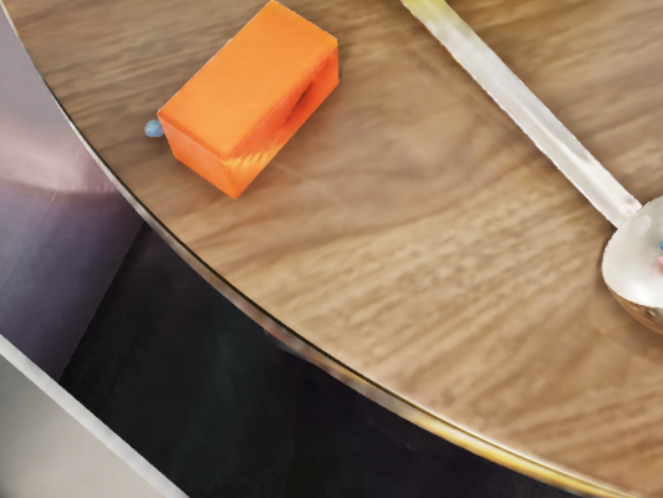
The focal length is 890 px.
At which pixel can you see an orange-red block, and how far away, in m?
(260, 91), 0.291 m

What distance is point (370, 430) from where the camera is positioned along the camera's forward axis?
132.1 cm

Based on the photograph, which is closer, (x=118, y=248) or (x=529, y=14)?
(x=529, y=14)

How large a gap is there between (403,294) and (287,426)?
3.492 feet

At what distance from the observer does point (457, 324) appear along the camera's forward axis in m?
0.293

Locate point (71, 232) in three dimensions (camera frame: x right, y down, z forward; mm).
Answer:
(-326, -21, 1116)

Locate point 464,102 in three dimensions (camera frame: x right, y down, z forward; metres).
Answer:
(0.048, -0.053, 0.323)

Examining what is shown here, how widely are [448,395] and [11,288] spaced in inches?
34.01

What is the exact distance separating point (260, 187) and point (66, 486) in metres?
0.117

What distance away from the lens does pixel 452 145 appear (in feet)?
1.040

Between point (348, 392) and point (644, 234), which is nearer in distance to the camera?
point (644, 234)

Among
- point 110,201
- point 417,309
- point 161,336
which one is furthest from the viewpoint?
point 161,336

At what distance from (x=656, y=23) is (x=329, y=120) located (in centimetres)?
12.8

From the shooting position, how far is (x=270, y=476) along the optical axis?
1.302 metres

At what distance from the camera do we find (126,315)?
4.602 ft

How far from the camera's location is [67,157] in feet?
3.573

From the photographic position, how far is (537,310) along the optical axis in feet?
0.965

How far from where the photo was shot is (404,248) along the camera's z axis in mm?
303
